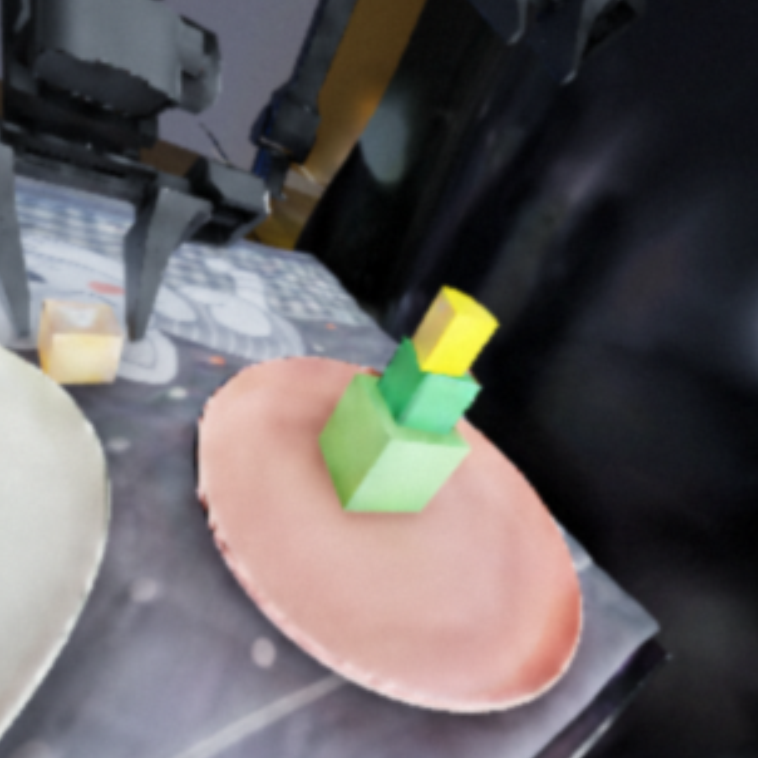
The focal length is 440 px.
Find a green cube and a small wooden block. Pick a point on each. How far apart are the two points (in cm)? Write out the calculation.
Green cube: pixel (367, 435), depth ~ 21.0 cm
Small wooden block: pixel (64, 325), depth ~ 19.9 cm
Gap across the image ~ 14.7 cm
Depth gap = 21.0 - 19.9 = 1.1 cm
Total distance = sqrt(gap across the image**2 + depth gap**2) = sqrt(14.7**2 + 1.1**2) = 14.7 cm
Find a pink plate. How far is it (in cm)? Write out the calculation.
Location: (370, 581)
Opposite edges: (213, 392), (558, 680)
Size in pixels = sqrt((558 - 213)**2 + (680 - 392)**2) = 449 px
Actual size ~ 18.9 cm
Distance = focal length * actual size / size in pixels = 440 * 18.9 / 449 = 18.5 cm
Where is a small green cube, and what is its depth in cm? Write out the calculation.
Location: (450, 395)
Opposite edges: (384, 371), (462, 413)
Size in pixels = sqrt((462 - 384)**2 + (413 - 371)**2) = 89 px
Actual size ~ 4.3 cm
Distance = focal length * actual size / size in pixels = 440 * 4.3 / 89 = 21.3 cm
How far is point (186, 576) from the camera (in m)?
0.16
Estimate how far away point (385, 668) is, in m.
0.16
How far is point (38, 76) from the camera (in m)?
0.18
